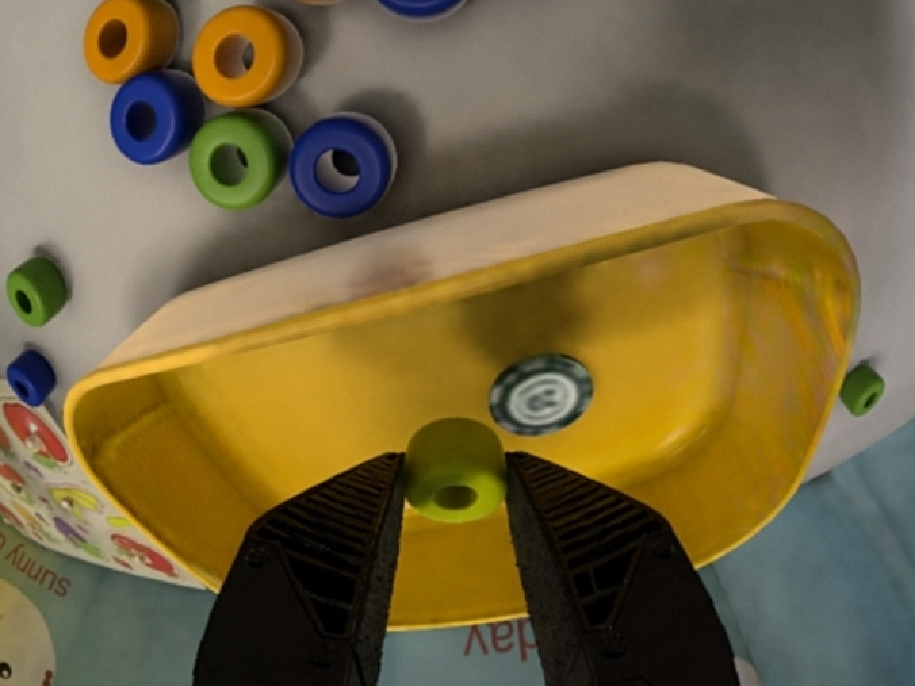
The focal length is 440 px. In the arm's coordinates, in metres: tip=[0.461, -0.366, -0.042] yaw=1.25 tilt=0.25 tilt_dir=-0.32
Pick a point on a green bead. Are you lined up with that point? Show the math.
Green bead: pixel (229, 173)
Where the gripper would land: (450, 370)
Offset right in the picture ~ -0.064 m
Offset up in the picture ~ 0.076 m
Picture right, in the arm's axes = (cos(yaw), sin(yaw)) = (cos(1.25), sin(1.25)) = (0.315, 0.949)
Picture up, in the arm's axes = (-sin(yaw), cos(yaw)) = (-0.949, 0.315)
Move = offset right * picture right + offset up * picture up = -0.064 * (0.315, 0.949) + 0.076 * (-0.949, 0.315) = (-0.092, -0.037) m
Goal = tip + move = (0.461, -0.366) + (-0.092, -0.037) = (0.369, -0.403) m
Length of the move = sqrt((-0.092)**2 + (-0.037)**2) = 0.099 m
Lined up (within 0.02 m)? 0.099 >= 0.02, so no
